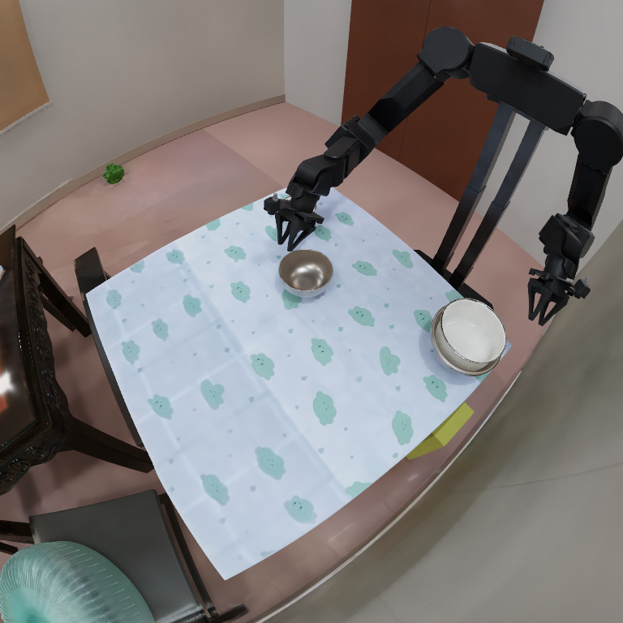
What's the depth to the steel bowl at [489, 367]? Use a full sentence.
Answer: The camera sees the steel bowl at [489, 367] at a depth of 24.1in.
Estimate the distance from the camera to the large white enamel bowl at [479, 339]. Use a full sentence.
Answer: In camera coordinates, the large white enamel bowl at [479, 339] has a depth of 27.1in.
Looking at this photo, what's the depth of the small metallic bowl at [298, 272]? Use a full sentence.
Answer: The small metallic bowl at [298, 272] sits 31.9in from the camera.
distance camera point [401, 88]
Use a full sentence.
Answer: The distance from the camera to point [401, 88] is 25.7in.
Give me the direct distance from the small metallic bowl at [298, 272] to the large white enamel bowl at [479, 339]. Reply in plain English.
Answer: Straight-line distance, the small metallic bowl at [298, 272] to the large white enamel bowl at [479, 339]: 18.7in.
